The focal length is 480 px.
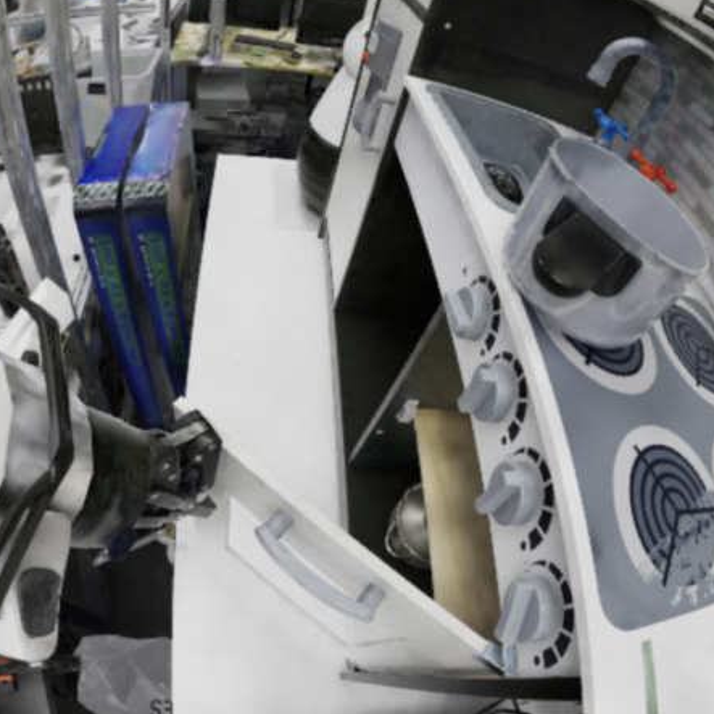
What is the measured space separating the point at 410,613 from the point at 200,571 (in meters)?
0.44

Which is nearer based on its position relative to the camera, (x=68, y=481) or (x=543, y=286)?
(x=68, y=481)

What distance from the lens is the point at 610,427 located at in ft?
0.82

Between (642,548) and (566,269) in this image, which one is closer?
(566,269)

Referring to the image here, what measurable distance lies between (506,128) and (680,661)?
1.863 ft

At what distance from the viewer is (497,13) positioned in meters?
0.44

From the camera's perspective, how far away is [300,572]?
27.5cm

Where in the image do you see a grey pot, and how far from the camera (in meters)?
(614, 274), 0.231 meters

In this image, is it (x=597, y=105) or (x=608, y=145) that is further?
(x=597, y=105)

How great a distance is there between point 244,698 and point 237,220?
963 millimetres

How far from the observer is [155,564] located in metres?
1.33

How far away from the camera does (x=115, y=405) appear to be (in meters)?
1.60

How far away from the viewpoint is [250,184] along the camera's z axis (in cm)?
115.4

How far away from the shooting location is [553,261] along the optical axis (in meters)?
0.19

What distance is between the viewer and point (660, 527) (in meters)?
0.22

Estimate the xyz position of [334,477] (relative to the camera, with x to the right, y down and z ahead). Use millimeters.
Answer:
(-35, 194, 749)

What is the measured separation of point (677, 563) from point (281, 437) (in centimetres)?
63.6

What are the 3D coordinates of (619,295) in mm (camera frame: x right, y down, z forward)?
(148, -38, 241)
